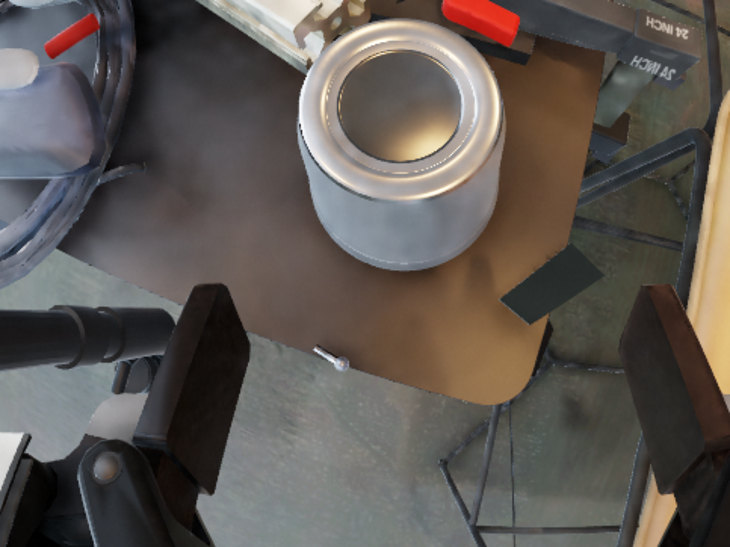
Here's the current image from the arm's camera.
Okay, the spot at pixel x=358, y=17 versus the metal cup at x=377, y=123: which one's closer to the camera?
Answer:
The metal cup at x=377, y=123 is closer to the camera.
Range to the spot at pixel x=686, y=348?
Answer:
7.0 cm or so.
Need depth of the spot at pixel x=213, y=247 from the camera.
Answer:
Estimated at 20.1 cm.
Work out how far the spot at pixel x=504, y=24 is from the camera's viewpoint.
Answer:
17.4 cm from the camera.
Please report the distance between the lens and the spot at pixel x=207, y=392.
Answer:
Estimated at 8.6 cm.
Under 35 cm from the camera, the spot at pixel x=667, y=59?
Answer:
yep
